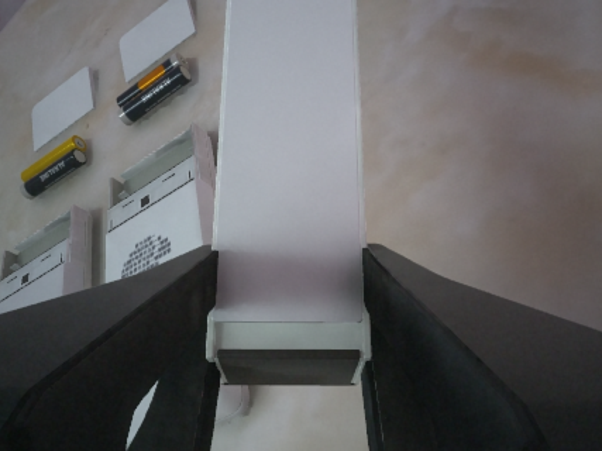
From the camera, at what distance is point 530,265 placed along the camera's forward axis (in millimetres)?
159

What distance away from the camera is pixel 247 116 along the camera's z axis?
111mm

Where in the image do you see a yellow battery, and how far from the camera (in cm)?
(47,161), 31.9 cm

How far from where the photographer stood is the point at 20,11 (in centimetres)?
48.4

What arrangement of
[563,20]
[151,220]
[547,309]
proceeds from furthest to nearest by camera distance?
[151,220] > [563,20] > [547,309]

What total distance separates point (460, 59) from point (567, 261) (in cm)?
8.7

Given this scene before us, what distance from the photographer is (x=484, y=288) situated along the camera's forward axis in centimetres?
16.4

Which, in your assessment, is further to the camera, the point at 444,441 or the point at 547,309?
the point at 547,309

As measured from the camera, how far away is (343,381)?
0.109 meters

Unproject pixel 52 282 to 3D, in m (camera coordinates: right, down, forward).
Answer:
(-0.110, 0.025, 0.252)

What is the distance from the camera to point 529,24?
19.5 centimetres

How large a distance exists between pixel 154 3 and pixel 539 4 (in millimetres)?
244

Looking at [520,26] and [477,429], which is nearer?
[477,429]

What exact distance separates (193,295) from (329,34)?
0.217 feet

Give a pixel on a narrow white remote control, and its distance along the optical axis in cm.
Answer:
[322, 351], 9.5 cm

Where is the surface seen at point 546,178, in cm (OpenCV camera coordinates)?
(7.3, -1.4, 16.8)

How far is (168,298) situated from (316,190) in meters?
0.046

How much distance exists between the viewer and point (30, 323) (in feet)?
0.174

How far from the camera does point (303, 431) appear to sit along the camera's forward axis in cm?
17.5
